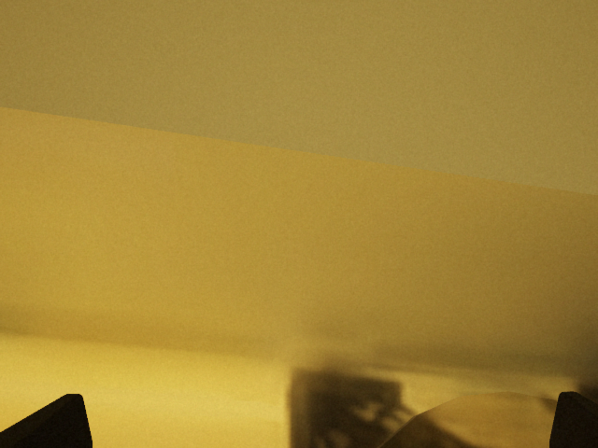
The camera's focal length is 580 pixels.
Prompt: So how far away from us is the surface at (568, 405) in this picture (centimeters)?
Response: 10.4 centimeters

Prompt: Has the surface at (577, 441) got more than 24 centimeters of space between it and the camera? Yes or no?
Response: No

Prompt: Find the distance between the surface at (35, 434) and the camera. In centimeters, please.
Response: 9.1 centimeters

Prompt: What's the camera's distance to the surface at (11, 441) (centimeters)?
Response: 8.7 centimeters

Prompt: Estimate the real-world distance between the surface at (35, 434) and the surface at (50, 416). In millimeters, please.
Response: 6 millimeters

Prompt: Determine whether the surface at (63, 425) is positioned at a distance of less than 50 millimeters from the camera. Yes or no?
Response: No

